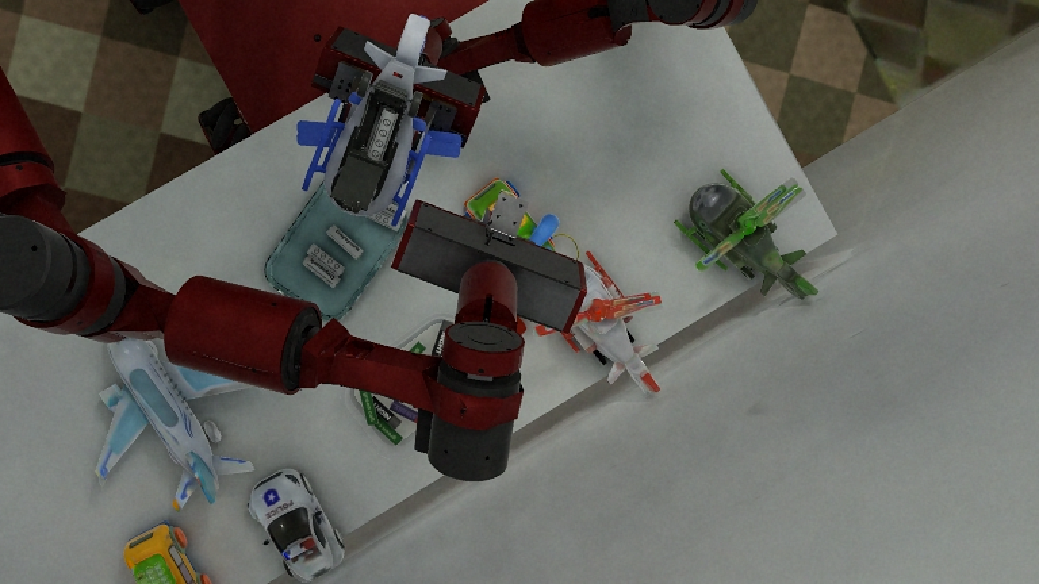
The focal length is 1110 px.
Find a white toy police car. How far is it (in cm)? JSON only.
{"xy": [303, 517], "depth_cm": 134.3}
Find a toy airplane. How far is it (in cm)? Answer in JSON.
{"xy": [144, 402], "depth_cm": 130.2}
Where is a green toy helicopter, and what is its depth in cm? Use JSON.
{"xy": [739, 230], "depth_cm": 132.4}
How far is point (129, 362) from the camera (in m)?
1.295
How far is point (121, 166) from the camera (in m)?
2.167
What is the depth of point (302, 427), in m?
1.388
